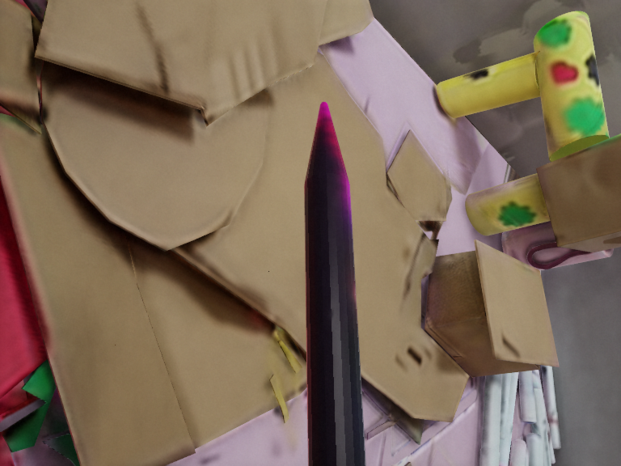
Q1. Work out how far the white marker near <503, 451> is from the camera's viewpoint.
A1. 47.6 cm

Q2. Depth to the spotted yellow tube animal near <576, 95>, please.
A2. 50.9 cm

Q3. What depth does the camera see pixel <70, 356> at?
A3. 22.8 cm

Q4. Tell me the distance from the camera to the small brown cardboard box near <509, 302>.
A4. 43.4 cm

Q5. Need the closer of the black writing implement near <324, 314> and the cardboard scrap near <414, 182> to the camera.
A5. the black writing implement

